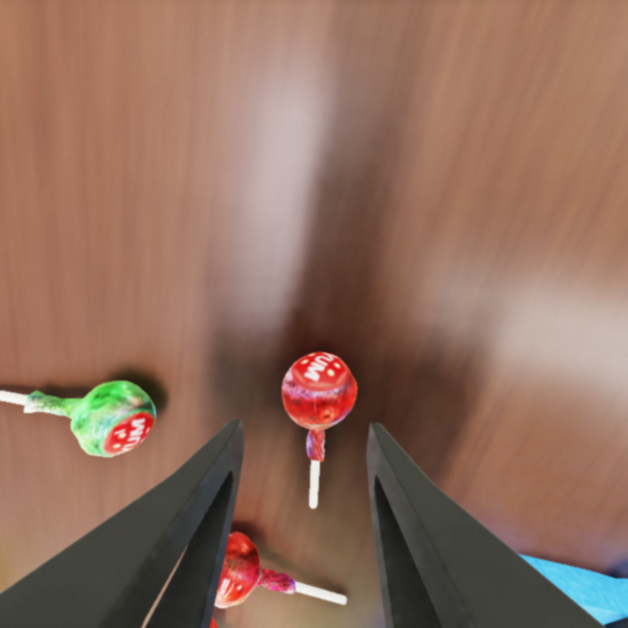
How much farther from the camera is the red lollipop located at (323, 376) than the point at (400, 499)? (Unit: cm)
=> The red lollipop located at (323, 376) is farther by 3.6 cm.
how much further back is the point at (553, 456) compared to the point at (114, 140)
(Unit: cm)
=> Just about 4.0 cm.
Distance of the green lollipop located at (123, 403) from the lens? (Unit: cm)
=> I'd estimate 11.7 cm.
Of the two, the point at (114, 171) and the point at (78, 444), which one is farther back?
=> The point at (78, 444) is the farther one.
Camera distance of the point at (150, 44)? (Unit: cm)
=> 9.6 cm or so.
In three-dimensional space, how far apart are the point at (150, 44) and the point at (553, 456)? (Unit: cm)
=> Around 20.7 cm, point to point.
